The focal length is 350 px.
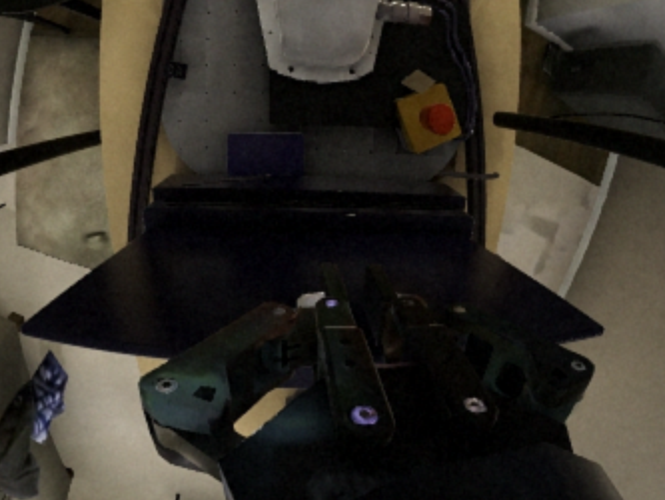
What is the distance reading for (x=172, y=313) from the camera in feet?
0.67

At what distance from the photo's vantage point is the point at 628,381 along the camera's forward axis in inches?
50.32

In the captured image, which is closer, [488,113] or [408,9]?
[408,9]

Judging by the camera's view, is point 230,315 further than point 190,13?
No

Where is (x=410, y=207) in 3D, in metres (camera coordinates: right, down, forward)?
(0.099, -0.053, 0.441)

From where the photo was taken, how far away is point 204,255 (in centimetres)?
31.3

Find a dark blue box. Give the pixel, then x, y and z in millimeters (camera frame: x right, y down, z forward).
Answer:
[274, 161], at (-77, -119, 461)

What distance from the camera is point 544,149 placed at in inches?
62.05

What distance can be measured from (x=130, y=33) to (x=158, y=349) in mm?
488

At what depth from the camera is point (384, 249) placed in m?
0.37

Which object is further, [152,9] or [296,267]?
[152,9]

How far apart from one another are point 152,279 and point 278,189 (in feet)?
0.72

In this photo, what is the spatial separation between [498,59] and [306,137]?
13.60 inches

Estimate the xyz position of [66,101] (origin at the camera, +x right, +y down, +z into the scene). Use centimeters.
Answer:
(-121.6, -67.9, 120.2)

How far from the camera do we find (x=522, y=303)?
249 mm

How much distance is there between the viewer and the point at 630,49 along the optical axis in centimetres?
93.5

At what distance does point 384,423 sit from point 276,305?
2.44 inches

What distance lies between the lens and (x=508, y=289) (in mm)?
275
